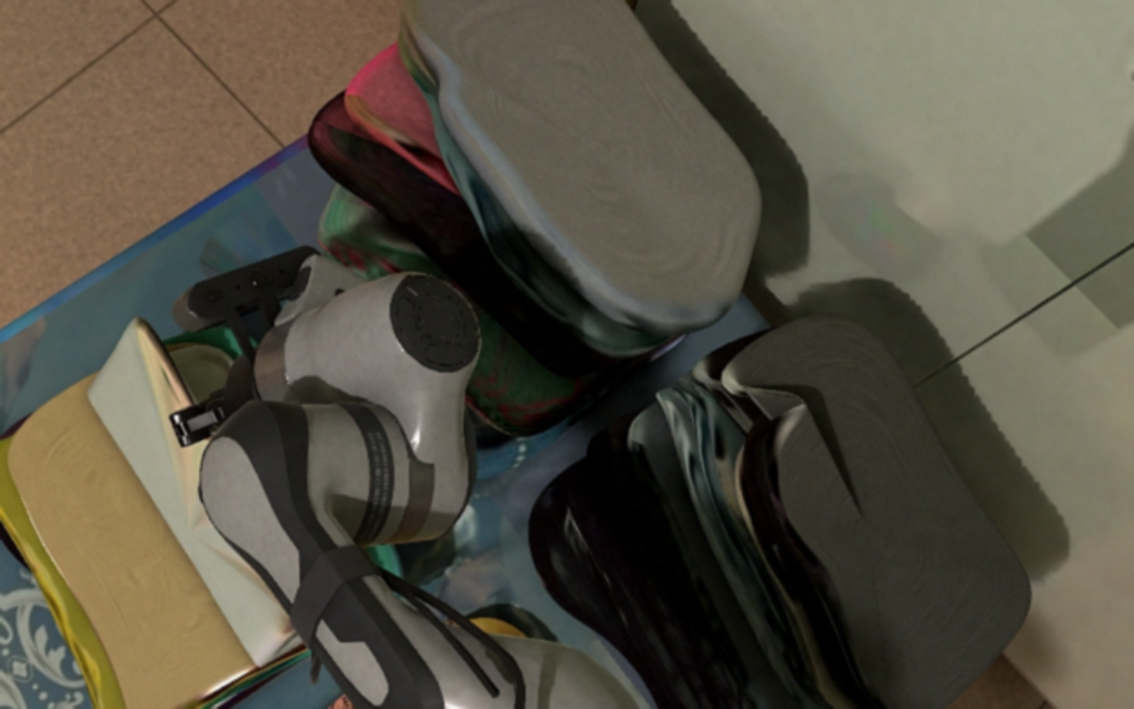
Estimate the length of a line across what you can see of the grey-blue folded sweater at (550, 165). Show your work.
Physical span ≈ 21.4 cm
Edge pixels: (469, 209), (692, 91)
Apparent span = √((692 − 469)² + (209 − 91)²) = 252 px
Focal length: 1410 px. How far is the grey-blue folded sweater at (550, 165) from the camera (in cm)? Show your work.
Depth = focal length × physical span / apparent span = 1410 × 21.4 / 252 = 119.7 cm
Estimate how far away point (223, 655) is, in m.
1.22
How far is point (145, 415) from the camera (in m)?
1.22
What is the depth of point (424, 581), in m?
1.38
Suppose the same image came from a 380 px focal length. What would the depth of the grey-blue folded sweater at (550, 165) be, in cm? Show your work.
Depth = focal length × physical span / apparent span = 380 × 21.4 / 252 = 32.3 cm
